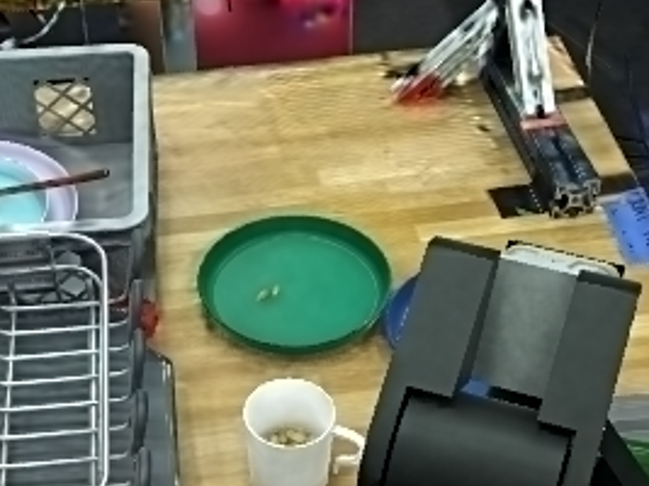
> Compute the norm of the vector from pixel [380, 460] to the green plate near [329, 295].
2.3 ft
> What's the camera depth reading for pixel [81, 164]?
4.5 ft
> What's the z-distance of the green plate near [329, 295] from the camera?
4.0 ft
> For pixel [76, 185] and pixel [465, 258], whose distance to the camera is larger?
pixel [76, 185]
> What distance separates pixel [263, 266] from the camera?
4.1 ft
> How far is pixel [380, 460] from me, looking through this camera?
1.7 ft
> What's the camera-distance offset of pixel [307, 321] beyond pixel [373, 450]?
2.2 ft
